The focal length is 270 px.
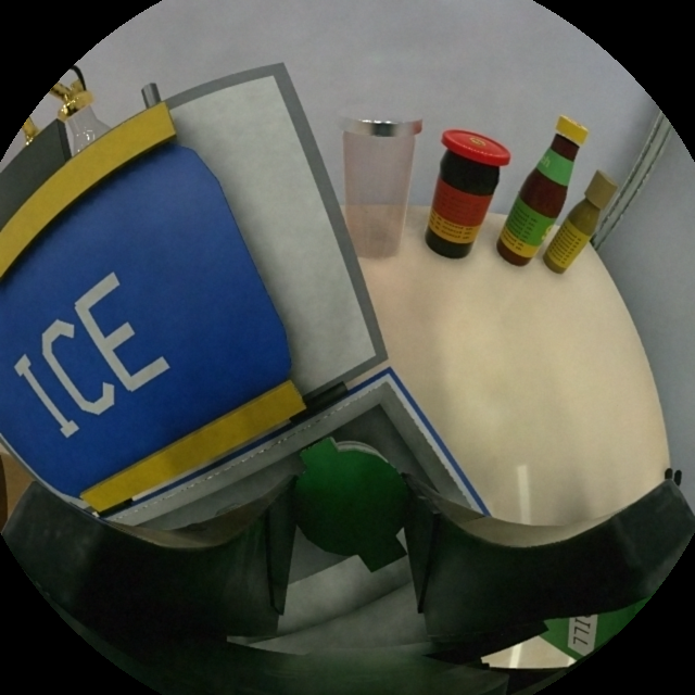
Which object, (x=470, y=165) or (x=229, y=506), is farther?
(x=470, y=165)

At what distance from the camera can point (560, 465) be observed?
178mm

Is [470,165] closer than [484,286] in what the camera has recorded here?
Yes

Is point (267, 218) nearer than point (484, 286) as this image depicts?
Yes

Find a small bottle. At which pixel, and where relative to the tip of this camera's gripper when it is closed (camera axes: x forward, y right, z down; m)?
[558, 254], offset (0.136, 0.262, -0.175)

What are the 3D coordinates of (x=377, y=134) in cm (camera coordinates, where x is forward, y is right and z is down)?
(15.2, 2.1, -15.3)

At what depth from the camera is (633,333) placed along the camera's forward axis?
235 mm

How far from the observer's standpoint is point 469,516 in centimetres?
6.3

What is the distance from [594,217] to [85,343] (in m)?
0.413

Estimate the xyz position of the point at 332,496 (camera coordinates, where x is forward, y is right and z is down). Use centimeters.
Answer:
(9.8, -0.6, 6.0)

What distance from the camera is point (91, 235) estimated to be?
5.3 cm

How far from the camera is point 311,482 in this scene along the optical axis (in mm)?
100

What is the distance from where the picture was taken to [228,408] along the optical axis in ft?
0.317

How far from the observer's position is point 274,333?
0.093 meters

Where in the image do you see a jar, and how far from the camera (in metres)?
(446, 229), 0.247 metres

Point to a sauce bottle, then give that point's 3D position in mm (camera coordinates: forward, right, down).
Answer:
(547, 192), at (182, 195, -150)

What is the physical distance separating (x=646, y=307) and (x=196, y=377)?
0.597m

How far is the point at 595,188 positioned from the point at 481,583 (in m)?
0.344

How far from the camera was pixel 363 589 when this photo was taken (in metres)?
0.142

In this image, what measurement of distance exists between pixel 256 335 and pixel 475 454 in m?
0.191
